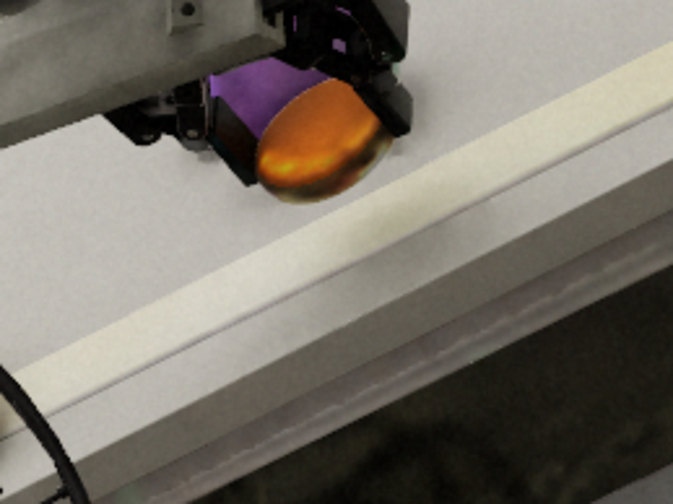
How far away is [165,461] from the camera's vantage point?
2.665 m

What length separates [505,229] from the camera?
2.612 m

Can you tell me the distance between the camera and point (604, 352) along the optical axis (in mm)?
3780

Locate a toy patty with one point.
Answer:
(315, 123)

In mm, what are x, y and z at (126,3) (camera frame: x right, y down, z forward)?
(-81, -96, 2449)

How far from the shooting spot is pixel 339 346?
2633mm

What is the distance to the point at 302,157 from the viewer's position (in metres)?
2.607

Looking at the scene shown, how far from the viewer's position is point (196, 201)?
107.53 inches

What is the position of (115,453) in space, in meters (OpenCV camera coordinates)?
(-0.092, 0.084, 2.657)

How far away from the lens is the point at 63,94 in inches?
96.53

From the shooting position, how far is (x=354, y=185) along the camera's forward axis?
8.799 ft
